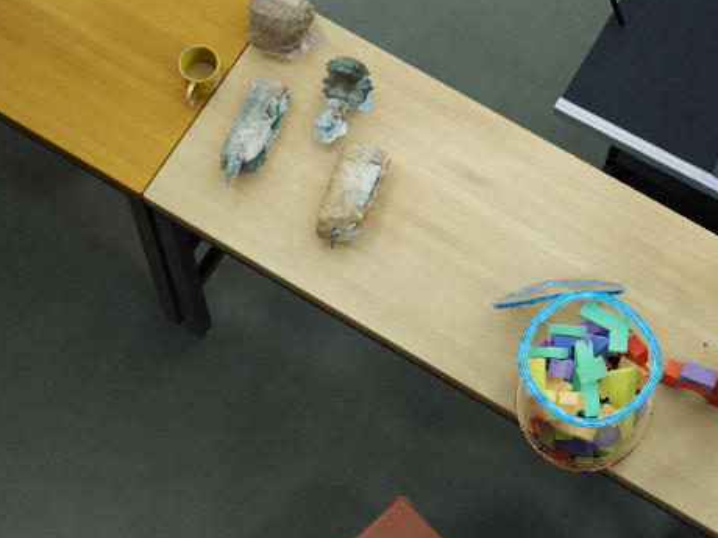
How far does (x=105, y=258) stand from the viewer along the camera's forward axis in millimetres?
5388

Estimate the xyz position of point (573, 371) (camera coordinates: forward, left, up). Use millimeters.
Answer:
(4026, -446, -214)

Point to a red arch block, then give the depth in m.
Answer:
[671, 368], 4.155 m

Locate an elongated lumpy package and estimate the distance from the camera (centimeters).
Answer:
[247, 122], 434.9 centimeters

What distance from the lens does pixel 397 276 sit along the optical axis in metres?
4.309

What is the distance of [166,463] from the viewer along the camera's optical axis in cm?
518.7

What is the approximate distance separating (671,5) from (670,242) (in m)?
0.662

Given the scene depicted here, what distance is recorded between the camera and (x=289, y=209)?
4.365 metres

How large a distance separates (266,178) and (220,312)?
1010mm

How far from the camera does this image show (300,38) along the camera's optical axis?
4422 mm

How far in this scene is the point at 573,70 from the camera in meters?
5.576

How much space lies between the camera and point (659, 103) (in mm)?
4568

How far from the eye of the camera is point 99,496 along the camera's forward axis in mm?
5158

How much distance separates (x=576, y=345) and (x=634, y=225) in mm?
458

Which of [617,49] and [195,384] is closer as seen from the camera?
[617,49]

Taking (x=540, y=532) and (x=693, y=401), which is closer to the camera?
(x=693, y=401)

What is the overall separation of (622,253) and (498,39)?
144.4cm

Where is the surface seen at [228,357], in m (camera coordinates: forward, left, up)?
(5.287, 0.356, -0.243)

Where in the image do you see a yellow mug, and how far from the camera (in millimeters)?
(199, 75), 4469 millimeters

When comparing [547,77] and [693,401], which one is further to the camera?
[547,77]
